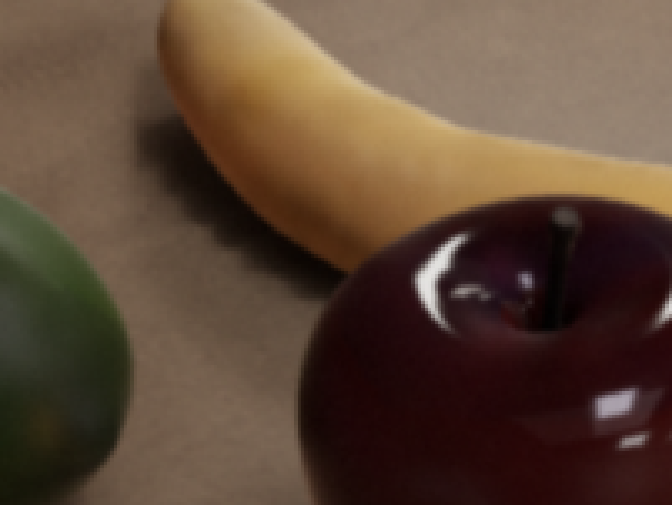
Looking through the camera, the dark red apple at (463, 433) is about 48 centimeters away.
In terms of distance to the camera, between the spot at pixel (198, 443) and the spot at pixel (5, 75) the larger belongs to the spot at pixel (5, 75).
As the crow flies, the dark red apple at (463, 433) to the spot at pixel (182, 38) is 22 centimeters.
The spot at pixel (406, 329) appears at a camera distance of 49 centimeters.
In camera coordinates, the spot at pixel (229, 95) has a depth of 66 centimeters.
